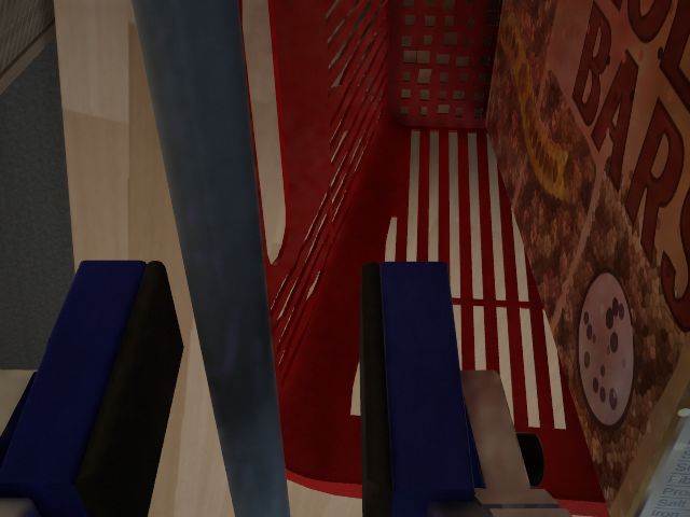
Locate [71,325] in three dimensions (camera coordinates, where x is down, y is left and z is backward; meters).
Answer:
(0.008, 0.034, -0.087)

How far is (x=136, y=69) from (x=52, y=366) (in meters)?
0.208

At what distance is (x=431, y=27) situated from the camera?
0.802 ft

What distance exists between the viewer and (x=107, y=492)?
0.246 ft

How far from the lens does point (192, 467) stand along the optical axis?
1.484ft

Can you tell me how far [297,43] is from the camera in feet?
0.494

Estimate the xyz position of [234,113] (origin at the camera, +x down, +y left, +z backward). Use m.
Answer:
(-0.013, 0.010, -0.066)

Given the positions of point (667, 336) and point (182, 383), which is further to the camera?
point (182, 383)

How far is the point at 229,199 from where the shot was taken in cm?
7.1

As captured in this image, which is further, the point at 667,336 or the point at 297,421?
the point at 297,421

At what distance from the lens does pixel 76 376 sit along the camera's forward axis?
82 mm

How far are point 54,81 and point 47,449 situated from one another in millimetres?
1223

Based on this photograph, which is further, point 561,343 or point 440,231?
point 440,231

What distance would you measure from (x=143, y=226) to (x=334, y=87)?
162 mm

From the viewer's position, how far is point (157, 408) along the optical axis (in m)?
0.094

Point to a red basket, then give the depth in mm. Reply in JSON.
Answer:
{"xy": [243, 373], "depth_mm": 88}

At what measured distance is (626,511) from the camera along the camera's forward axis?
0.445 feet
